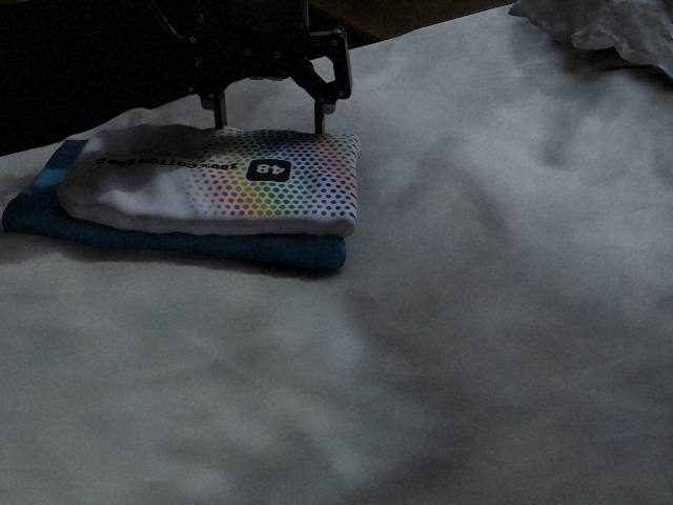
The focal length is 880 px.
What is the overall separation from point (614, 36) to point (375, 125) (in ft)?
0.885

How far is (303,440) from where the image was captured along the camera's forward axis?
0.568 m

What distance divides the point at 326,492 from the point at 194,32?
42.5 centimetres

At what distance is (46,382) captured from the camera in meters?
0.591

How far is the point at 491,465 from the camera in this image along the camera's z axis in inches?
21.57

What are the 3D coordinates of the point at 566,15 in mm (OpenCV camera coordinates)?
(264, -273, 1013)

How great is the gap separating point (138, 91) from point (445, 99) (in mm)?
1738

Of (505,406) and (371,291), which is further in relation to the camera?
(371,291)

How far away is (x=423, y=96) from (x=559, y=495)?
530mm

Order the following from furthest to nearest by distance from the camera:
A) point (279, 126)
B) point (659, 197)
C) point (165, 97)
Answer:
point (165, 97) → point (279, 126) → point (659, 197)

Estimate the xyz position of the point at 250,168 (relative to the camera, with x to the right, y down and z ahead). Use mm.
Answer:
(-73, -71, 747)

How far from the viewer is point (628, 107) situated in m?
0.878

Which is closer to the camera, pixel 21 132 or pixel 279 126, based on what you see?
pixel 279 126

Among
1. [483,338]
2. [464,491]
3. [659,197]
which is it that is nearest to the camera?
[464,491]

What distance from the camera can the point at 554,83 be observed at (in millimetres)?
945

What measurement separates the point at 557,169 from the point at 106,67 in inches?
82.42

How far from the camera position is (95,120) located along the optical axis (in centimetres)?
236.4

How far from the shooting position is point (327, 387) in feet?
1.983

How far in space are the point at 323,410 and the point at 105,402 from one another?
0.470 ft

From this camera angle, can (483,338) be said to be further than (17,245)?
No

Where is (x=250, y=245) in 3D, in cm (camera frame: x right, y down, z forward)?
(-6.8, -0.5, 70.1)

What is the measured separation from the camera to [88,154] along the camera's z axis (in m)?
0.778

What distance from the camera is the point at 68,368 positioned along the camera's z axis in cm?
60.3
